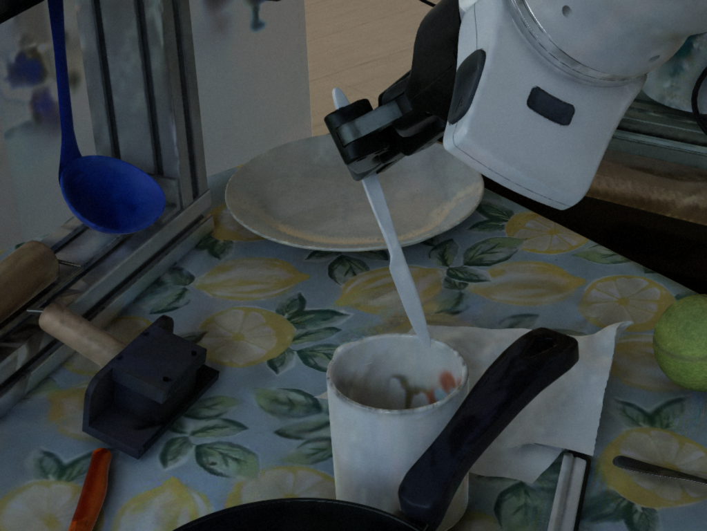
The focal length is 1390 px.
<question>Work out how far the black saucepan at pixel <522, 358> is from the metal spoon at pixel <619, 460>. Use millimetres.</question>
<answer>139 millimetres</answer>
<question>If I'm looking through this camera, how far away is the black saucepan at pixel <522, 358>, in millimetres?</question>
<answer>791 millimetres</answer>
<question>Less than 700 millimetres from the camera: is that where the blue ladle at pixel <123, 205> is? Reply YES or NO.</question>
<answer>NO</answer>
<question>depth from camera for the white plastic knife at pixel <418, 317>
Use millimetres.</question>
<answer>788 millimetres</answer>
<question>Which is the far one, the metal spoon at pixel <619, 460> or the surface at <529, 50>?</question>
<answer>the metal spoon at pixel <619, 460></answer>
<question>Figure out whether the surface at <185, 24> or the long narrow bar at pixel <572, 494> is nearer the camera.</question>
<answer>the long narrow bar at pixel <572, 494></answer>
<question>Tell me the distance between the camera and the surface at <517, 268>. Use millimetres.</question>
<answer>1105 millimetres</answer>
<question>Distance between the surface at <125, 72> and the blue ladle at pixel <123, 205> please
Use millimetres.</question>
<answer>104 millimetres</answer>
